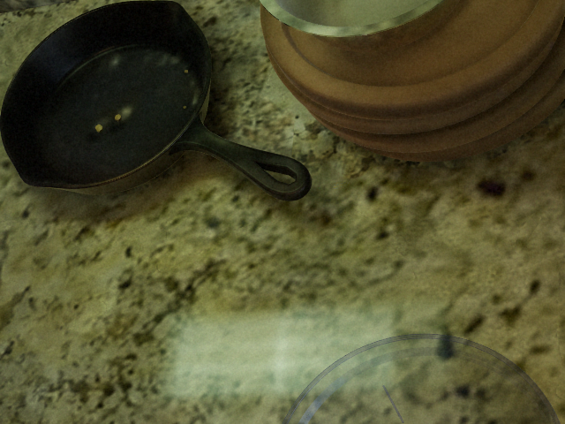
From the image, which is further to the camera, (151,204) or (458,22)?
(151,204)

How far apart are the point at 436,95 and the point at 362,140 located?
71mm

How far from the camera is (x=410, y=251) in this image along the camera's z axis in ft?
2.216

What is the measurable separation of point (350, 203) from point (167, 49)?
0.202 m

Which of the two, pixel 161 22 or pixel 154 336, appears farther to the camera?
pixel 161 22

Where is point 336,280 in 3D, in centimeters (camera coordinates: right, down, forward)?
(3.3, 4.1, 68.0)

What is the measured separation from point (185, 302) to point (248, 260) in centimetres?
4.7

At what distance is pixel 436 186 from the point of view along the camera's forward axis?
2.275 ft

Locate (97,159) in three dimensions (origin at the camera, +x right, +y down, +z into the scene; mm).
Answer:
(-128, -36, 782)

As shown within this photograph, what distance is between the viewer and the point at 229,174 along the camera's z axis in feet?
2.450

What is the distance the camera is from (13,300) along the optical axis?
0.747m

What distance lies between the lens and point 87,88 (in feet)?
2.693

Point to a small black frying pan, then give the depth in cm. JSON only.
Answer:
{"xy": [110, 77], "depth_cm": 82.0}

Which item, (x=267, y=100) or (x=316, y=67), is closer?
(x=316, y=67)

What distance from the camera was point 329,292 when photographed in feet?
2.222

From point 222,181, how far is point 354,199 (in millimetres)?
94

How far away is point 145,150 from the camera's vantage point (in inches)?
30.45

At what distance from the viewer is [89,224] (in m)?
0.761
